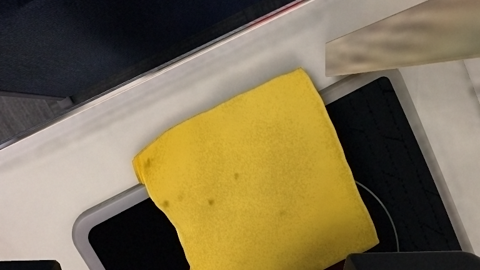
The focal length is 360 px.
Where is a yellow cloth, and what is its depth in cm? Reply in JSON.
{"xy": [260, 198], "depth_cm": 18.4}
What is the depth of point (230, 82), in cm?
18.6
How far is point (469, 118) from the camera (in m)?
0.206
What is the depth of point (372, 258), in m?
0.049
